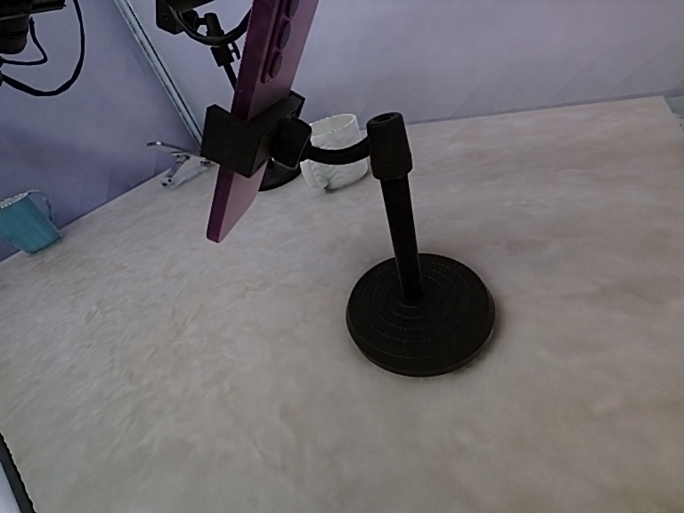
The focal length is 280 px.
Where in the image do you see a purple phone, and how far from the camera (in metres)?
[279,32], 0.114 metres

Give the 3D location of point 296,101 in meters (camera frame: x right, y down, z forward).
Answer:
(-0.029, -0.098, 0.180)

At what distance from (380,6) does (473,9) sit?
0.164m

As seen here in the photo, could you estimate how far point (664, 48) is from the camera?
40.3 cm

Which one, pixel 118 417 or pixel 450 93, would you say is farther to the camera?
pixel 450 93

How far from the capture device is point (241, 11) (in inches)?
25.76

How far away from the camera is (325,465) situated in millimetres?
168

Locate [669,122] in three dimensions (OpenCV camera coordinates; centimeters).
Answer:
(39.8, -16.3, 34.7)

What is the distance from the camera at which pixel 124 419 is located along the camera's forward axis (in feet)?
0.756

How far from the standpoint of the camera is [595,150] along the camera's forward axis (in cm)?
34.4

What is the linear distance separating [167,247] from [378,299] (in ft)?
1.270

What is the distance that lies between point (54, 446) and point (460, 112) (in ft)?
2.402

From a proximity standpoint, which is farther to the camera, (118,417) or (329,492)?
(118,417)

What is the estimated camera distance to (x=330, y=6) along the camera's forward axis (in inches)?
22.18

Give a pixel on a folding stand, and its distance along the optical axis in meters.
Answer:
(165, 181), 0.702 meters

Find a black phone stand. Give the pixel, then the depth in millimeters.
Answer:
(420,329), 198 millimeters

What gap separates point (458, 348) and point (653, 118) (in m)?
0.440

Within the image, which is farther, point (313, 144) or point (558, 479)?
point (313, 144)

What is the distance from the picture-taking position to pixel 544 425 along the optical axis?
0.155 meters

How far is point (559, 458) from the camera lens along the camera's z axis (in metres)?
0.143
